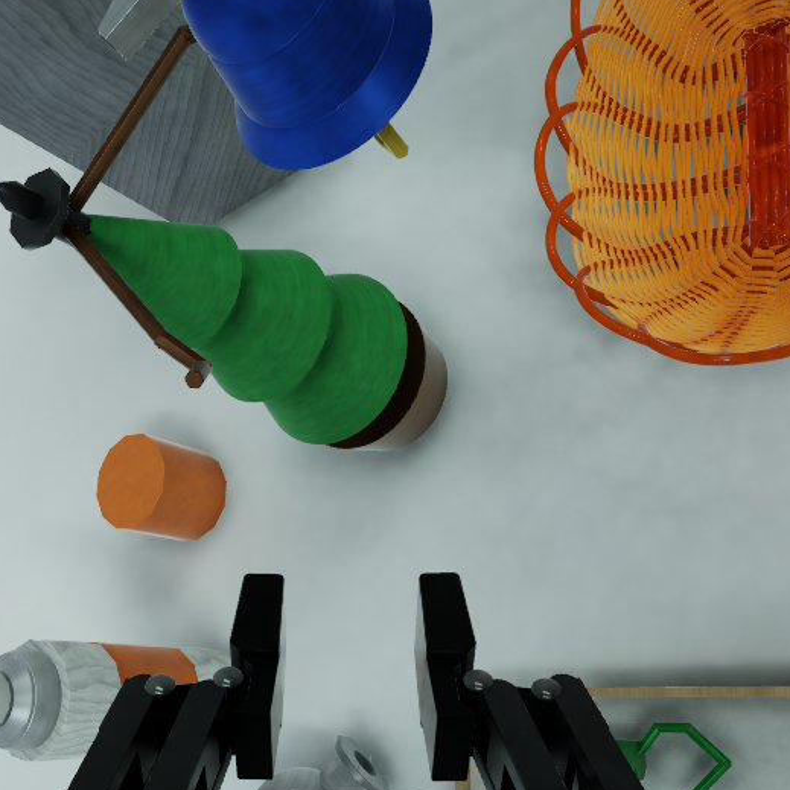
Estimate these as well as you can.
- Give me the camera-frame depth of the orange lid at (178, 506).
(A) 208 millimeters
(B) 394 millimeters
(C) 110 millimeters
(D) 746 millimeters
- B
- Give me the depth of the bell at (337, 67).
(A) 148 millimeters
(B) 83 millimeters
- A
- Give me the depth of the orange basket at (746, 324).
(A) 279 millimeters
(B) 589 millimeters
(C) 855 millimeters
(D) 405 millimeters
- A
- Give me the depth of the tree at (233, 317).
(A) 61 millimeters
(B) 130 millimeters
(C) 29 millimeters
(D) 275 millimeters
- D
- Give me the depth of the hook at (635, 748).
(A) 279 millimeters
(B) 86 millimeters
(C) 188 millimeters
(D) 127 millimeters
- A
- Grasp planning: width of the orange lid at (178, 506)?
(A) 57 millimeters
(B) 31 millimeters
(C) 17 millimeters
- A
